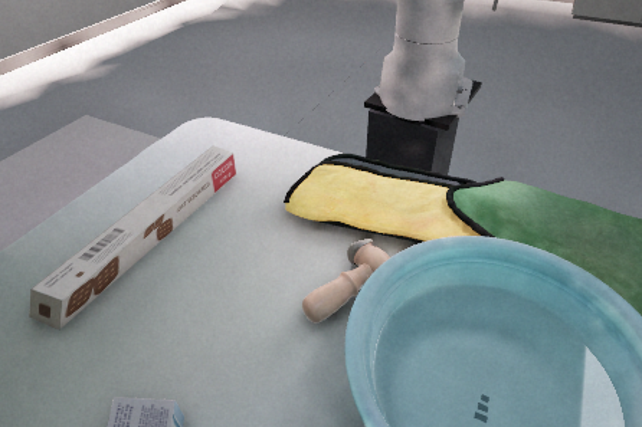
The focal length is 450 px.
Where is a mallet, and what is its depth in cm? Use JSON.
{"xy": [370, 258], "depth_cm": 52.6}
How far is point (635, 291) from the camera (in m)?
0.51
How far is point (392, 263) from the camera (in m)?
0.43
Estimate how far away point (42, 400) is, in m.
0.43
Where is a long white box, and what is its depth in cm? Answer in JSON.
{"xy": [169, 201], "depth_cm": 58.7}
